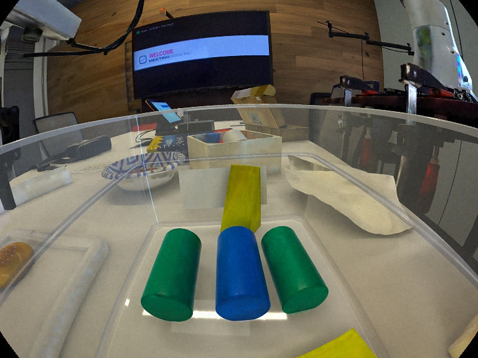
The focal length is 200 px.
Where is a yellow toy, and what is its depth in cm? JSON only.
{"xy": [243, 212], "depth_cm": 16.5}
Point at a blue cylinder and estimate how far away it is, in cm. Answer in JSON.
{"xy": [236, 243], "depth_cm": 11.7}
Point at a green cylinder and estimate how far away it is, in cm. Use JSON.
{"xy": [305, 287], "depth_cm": 8.5}
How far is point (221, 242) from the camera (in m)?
0.125
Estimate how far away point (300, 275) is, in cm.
9.4
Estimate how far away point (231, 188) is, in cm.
17.4
